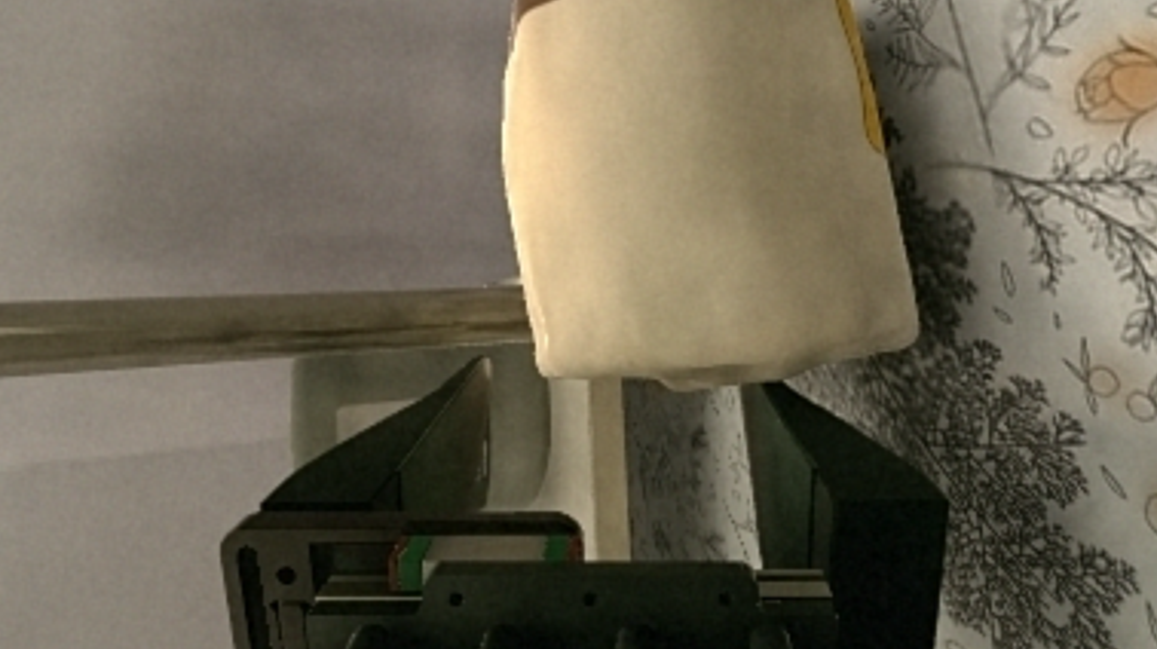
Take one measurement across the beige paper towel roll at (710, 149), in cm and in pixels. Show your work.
True size ~ 10.2 cm
Endpoints: (505, 186), (877, 120)
Size in the image = sqrt((877 - 505)**2 + (186 - 120)**2) = 378 px
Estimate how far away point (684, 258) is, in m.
0.145
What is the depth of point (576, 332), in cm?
15.2
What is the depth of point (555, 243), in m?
0.161
